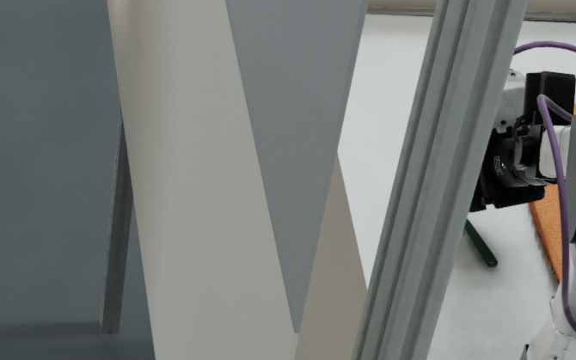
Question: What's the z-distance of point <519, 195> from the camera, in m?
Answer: 2.1 m

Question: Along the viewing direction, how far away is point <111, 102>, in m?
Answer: 3.5 m

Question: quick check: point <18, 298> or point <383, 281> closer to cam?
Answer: point <383, 281>

